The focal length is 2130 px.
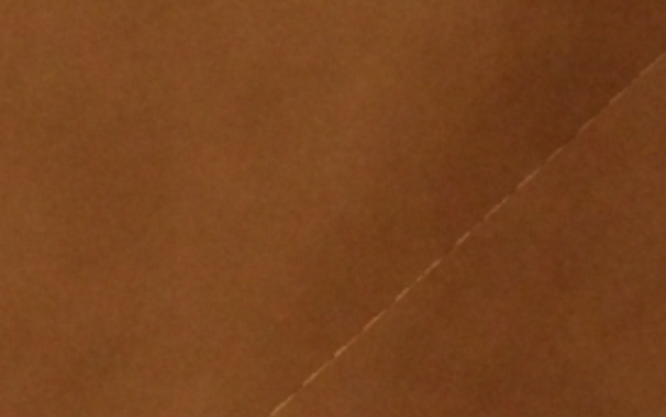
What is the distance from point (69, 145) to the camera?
0.668 metres

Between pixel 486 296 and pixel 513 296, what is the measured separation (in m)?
0.013

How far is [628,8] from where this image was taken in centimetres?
77.0

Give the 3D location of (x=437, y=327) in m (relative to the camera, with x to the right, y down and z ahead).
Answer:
(0.038, 0.043, 0.779)

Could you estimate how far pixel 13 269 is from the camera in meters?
0.674

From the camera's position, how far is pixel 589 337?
2.695ft

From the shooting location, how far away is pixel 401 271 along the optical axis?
0.760m

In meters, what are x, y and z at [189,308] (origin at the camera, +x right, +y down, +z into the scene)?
(-0.048, 0.034, 0.716)

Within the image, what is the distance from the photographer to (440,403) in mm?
793

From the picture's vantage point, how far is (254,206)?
71.5 cm

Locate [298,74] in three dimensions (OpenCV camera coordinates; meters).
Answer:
(-0.011, -0.044, 0.704)

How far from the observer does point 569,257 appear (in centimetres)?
80.0

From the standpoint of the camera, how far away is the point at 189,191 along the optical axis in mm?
699
